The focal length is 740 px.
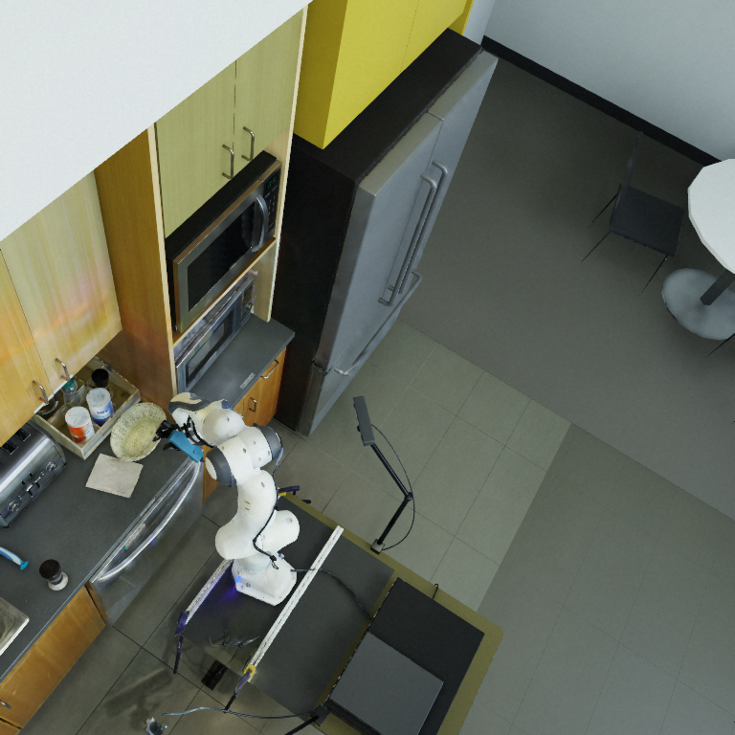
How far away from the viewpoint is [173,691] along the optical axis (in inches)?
119.61

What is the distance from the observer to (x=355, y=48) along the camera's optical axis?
2.00m

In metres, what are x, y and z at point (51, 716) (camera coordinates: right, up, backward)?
(-1.249, -1.378, -2.915)

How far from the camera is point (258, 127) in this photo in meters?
2.00

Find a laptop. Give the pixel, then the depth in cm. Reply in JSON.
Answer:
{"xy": [406, 685], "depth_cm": 236.2}

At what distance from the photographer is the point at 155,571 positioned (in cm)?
327.0

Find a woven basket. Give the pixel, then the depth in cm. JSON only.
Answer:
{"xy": [126, 451], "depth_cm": 263.4}

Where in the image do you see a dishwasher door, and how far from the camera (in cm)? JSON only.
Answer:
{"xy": [159, 538], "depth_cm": 289.0}

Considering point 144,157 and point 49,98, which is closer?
point 49,98

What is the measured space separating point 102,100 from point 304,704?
1.95 m

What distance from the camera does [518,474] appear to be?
3.85 metres

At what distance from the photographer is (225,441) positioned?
82.13 inches

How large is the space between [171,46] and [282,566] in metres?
1.76

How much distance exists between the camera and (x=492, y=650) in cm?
254.9

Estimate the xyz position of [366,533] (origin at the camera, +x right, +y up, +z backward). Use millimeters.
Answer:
(-7, -795, -3535)

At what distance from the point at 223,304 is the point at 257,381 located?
444 millimetres

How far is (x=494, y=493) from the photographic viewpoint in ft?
12.36

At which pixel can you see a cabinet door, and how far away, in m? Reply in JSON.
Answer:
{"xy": [77, 620], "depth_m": 2.652}

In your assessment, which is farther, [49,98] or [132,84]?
[132,84]

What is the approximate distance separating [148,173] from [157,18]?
2.013 feet

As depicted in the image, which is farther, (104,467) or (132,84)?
(104,467)
